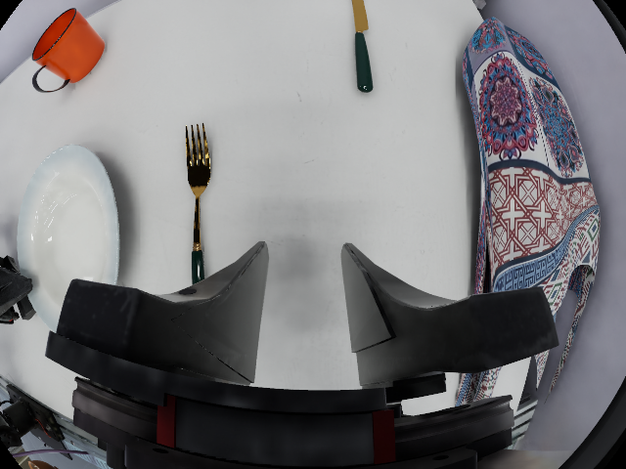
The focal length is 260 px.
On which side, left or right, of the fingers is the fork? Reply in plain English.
Left!
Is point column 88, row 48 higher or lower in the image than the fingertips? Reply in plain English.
Point column 88, row 48 is higher in the image.
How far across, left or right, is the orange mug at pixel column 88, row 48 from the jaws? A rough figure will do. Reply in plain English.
From here, 30 centimetres to the left.
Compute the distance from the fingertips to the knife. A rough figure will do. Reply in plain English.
I estimate 19 centimetres.
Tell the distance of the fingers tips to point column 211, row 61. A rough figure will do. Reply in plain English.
It's 24 centimetres.
